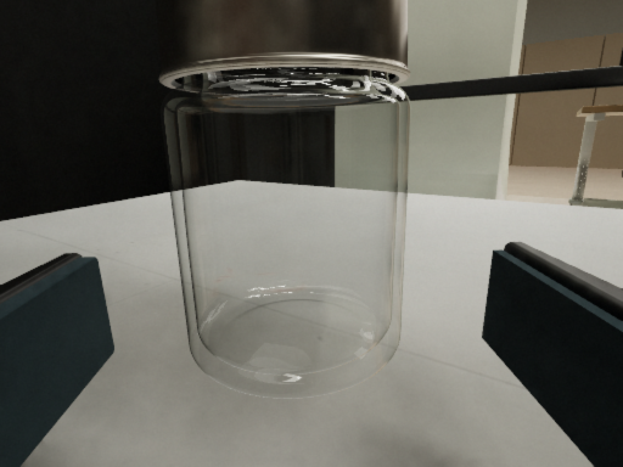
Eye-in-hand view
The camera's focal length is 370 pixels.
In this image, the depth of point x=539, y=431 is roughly 0.09 metres.
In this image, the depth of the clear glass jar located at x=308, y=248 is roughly 0.09 metres.
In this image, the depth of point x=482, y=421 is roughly 0.09 metres.
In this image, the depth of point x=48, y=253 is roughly 0.24 metres.
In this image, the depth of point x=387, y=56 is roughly 0.09 metres.
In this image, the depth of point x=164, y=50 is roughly 0.09 metres.
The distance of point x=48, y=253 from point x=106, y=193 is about 0.96 metres.
